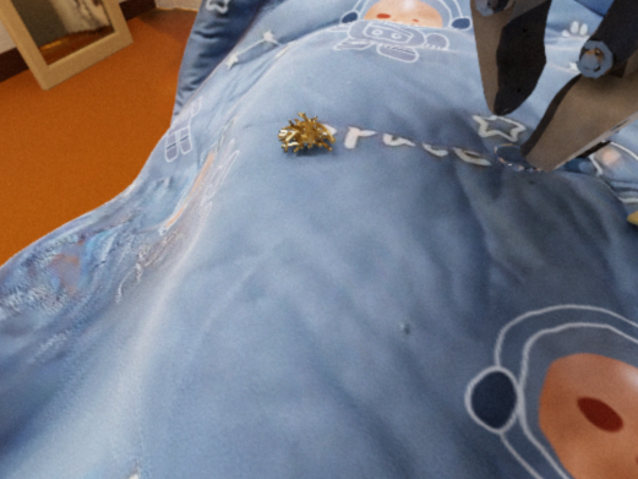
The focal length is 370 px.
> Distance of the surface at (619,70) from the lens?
8.9 centimeters
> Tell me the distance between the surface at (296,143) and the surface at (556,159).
8.2 centimeters
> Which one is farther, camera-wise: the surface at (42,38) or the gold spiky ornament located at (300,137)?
The surface at (42,38)
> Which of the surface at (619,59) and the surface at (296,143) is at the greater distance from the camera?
The surface at (296,143)
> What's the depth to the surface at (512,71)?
13.3 centimeters
